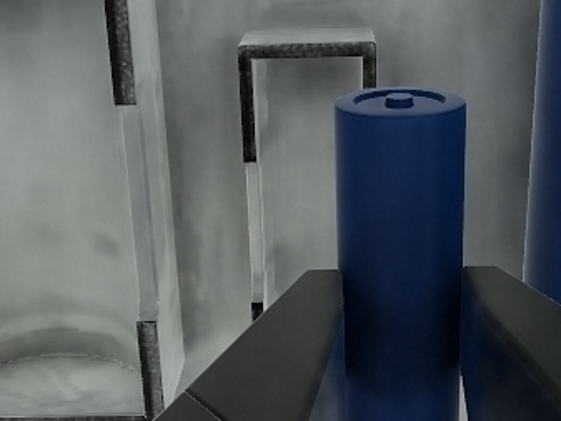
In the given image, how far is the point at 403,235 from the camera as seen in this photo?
0.324 ft

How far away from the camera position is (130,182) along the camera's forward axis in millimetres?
133

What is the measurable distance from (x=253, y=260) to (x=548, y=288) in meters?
0.043

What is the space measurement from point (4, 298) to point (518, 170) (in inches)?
3.32

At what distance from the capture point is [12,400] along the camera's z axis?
148 mm

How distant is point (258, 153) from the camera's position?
0.140 meters

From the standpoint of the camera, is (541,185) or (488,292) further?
(541,185)

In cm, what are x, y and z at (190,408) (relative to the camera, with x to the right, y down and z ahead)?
(-0.7, 1.5, 7.3)

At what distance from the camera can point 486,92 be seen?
0.144 m

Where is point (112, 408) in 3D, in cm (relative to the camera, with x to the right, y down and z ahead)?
(-2.5, 3.0, 14.4)

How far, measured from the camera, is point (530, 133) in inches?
5.73

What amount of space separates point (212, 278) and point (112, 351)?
0.021 meters

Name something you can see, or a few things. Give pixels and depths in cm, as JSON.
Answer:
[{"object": "thin blue rod", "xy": [390, 233], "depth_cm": 9.9}]

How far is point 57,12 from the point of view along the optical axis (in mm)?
142

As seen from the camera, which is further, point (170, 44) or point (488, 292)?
point (170, 44)

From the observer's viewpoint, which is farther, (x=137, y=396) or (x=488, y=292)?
(x=137, y=396)

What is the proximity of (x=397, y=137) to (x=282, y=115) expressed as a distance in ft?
0.167

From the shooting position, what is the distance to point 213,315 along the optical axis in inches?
6.22
